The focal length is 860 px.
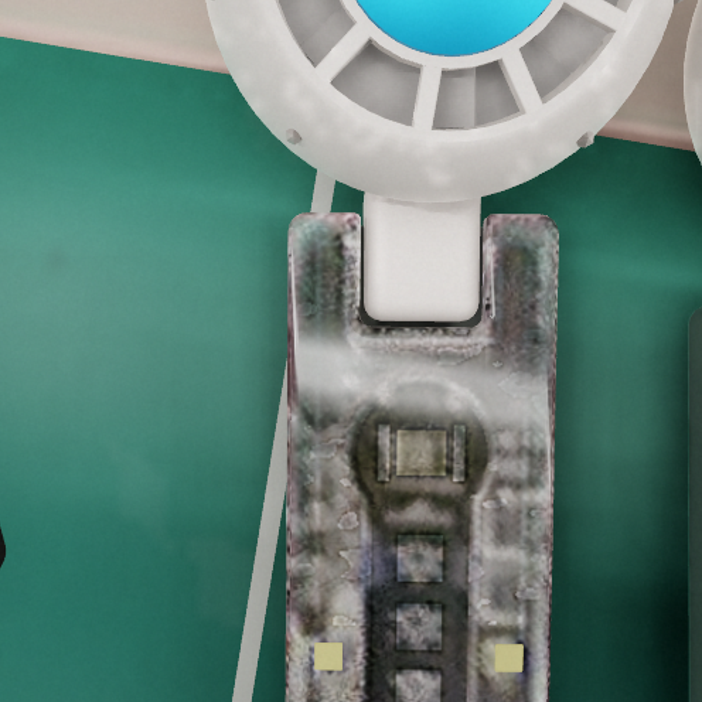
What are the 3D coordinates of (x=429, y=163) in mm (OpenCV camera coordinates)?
(10, -23, 109)

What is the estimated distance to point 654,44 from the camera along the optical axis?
0.111m

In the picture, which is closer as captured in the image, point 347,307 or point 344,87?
point 344,87

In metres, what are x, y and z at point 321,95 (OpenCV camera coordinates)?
(-0.003, -0.030, 0.104)

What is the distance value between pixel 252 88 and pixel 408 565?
76 mm

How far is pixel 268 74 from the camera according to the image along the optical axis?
10.8 centimetres

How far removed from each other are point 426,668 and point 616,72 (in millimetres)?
92

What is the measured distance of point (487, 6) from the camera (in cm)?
10.1

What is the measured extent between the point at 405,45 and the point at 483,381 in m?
0.055

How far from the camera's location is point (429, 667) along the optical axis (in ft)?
0.451

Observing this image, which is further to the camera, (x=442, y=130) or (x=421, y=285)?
(x=421, y=285)

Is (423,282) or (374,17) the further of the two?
(423,282)

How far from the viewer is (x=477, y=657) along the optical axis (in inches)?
5.41

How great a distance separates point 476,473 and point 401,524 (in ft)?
0.047

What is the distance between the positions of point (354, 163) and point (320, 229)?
0.024m

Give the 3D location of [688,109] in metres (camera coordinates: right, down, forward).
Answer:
(0.051, -0.036, 0.131)

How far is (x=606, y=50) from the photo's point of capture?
104 millimetres

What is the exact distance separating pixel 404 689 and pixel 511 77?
94mm

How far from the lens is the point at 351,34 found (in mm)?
103

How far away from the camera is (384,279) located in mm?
137

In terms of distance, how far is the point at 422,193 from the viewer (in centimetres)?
12.0
